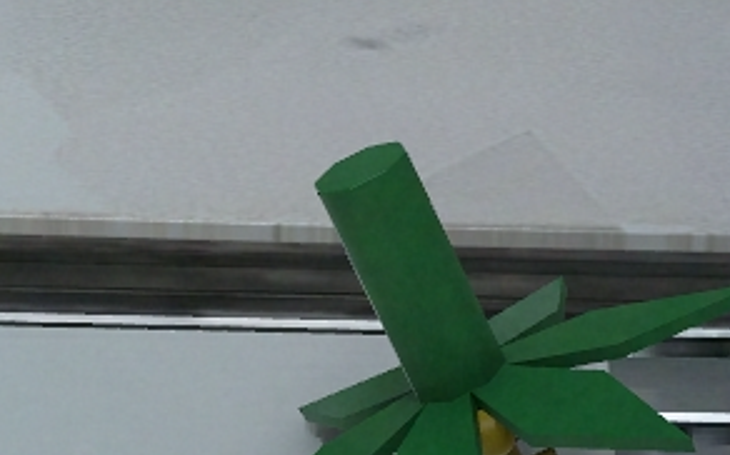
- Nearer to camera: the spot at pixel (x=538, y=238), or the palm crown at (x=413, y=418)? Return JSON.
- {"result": "palm crown at (x=413, y=418)"}
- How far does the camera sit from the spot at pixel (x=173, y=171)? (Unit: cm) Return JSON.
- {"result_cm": 72.0}
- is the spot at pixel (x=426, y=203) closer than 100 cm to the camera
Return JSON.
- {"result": true}
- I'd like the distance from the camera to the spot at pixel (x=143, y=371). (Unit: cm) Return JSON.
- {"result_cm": 67.0}
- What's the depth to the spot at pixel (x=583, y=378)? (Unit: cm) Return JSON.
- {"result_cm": 59.8}
